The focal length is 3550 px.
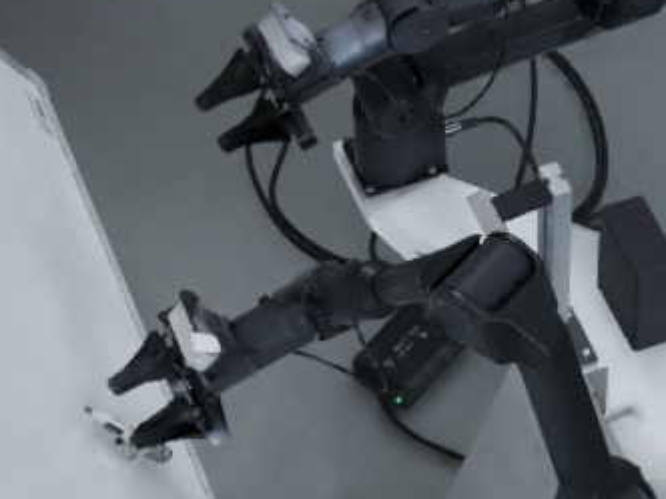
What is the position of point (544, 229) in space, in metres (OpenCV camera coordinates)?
(0.208, -0.020, 3.484)

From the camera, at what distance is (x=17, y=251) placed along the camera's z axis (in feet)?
11.734

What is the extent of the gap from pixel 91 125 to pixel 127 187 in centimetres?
12.2

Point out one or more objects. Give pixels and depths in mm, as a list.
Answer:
- whiteboard marker (121, 445): 3466 mm

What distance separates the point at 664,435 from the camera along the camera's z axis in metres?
3.668

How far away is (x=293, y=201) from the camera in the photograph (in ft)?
15.462

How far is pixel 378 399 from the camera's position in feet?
14.788

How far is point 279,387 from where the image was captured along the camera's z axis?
452.4cm

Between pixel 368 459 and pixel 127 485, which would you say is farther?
pixel 368 459

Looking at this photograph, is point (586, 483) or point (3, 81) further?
point (3, 81)

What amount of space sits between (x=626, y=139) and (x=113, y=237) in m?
0.701

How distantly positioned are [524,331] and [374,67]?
57.7 centimetres

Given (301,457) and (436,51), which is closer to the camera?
(436,51)

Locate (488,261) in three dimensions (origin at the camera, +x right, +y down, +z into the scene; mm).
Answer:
(140, 11, 3197)

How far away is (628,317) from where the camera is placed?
12.179 feet

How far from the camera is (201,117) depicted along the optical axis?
4.809 m

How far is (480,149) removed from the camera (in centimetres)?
475.8
